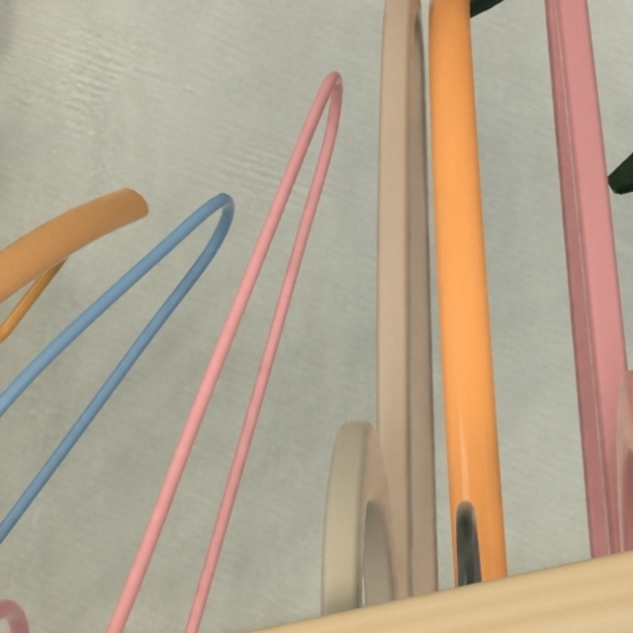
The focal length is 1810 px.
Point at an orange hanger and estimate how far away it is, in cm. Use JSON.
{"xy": [469, 328], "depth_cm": 41.4}
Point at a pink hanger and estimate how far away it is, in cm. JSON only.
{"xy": [272, 342], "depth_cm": 55.1}
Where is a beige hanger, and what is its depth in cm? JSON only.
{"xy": [401, 521], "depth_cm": 40.9}
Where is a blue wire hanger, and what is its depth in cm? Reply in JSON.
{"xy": [175, 237], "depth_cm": 50.4}
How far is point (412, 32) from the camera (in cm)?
49.7
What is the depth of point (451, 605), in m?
0.271
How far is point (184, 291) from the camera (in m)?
0.545
